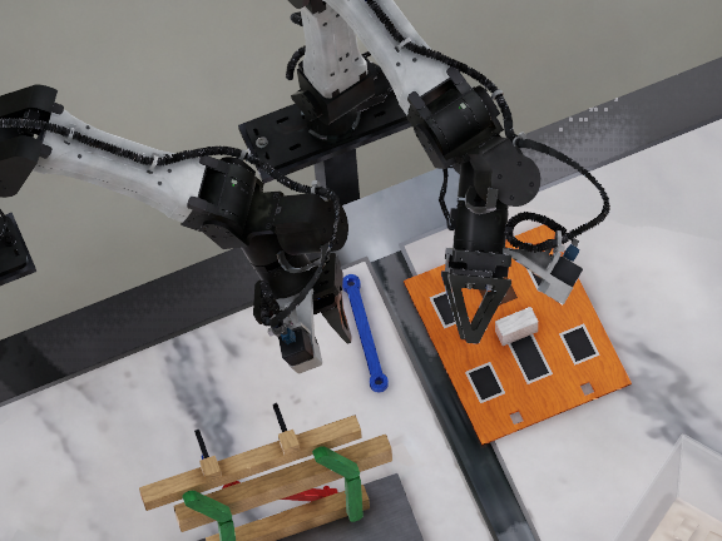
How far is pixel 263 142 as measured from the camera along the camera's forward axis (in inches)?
181.50

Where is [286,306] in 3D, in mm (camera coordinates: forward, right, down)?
(4237, -82, 39)

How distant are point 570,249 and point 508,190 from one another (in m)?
0.14

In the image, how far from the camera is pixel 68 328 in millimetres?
4546

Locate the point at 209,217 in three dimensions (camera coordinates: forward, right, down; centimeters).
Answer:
(420.1, -16.4, -5.8)

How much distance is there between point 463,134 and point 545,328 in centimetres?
41.5

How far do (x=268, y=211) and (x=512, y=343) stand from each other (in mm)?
420

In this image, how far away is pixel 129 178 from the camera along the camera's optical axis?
4.18m

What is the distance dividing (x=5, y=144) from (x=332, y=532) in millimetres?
610

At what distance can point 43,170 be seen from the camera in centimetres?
418.7

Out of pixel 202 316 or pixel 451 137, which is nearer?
pixel 451 137

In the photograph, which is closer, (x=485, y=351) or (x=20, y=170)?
(x=20, y=170)

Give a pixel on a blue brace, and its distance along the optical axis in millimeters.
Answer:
(366, 338), 4513 millimeters

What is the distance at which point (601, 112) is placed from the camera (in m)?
4.64

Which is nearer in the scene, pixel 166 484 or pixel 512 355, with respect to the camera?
pixel 166 484

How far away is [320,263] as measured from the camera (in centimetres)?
422.8

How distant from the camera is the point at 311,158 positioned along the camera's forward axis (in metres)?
4.62

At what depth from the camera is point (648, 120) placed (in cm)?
463.6
